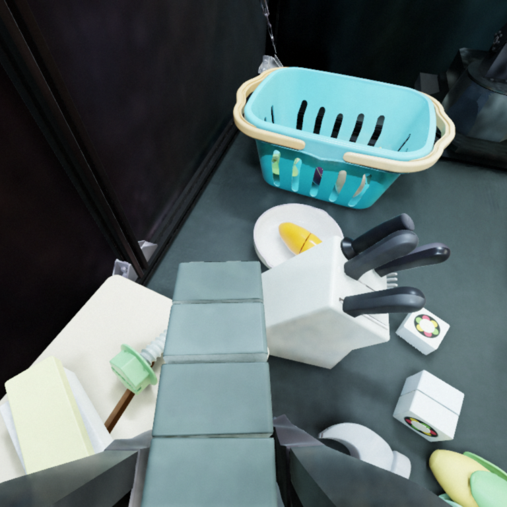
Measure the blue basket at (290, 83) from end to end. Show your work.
True size: about 24.9 cm
Opposite edges: (233, 118), (438, 159)
Size in the image = sqrt((438 - 233)^2 + (159 - 118)^2) = 209 px
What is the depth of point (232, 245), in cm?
40.7
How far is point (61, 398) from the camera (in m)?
0.164
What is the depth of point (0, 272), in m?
0.204
